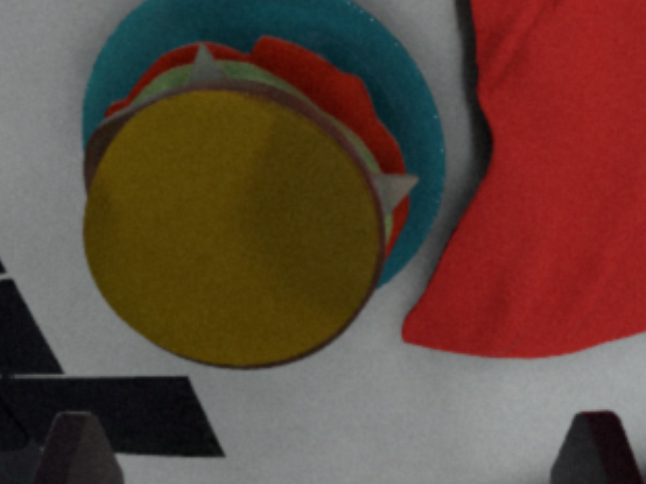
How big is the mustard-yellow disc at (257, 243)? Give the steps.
Real span ~ 6.1 cm
Edges: (99, 165), (364, 297)
Apparent span = sqrt((364 - 99)**2 + (297 - 165)**2) = 296 px
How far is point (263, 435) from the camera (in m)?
0.236
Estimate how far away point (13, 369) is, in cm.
23.7
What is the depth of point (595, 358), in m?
0.192
